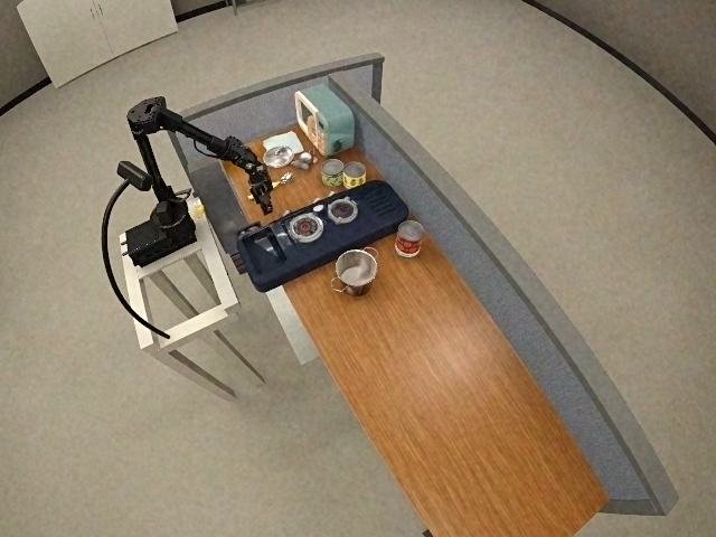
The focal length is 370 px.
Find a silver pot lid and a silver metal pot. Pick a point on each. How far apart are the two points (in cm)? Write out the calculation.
Silver pot lid: at (284, 158), depth ≈ 107.4 cm
Silver metal pot: at (360, 281), depth ≈ 87.7 cm
Gap across the image ≈ 43.5 cm
Depth gap = 107.4 - 87.7 = 19.7 cm
Straight-line distance = √(gap across the image² + depth gap²) = √(43.5² + 19.7²) = 47.8 cm
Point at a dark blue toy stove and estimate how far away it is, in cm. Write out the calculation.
Pixel: (285, 241)
Edge pixels: (244, 264), (397, 194)
Span in the image = √((397 - 244)² + (264 - 194)²) = 168 px
Actual span ≈ 43.4 cm
Depth = focal length · actual span / span in the image = 370 · 43.4 / 168 = 95.6 cm
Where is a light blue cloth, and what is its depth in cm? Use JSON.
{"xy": [293, 140], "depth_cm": 112.8}
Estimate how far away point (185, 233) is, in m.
0.880
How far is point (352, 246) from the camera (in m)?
0.895
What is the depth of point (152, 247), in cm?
84.5
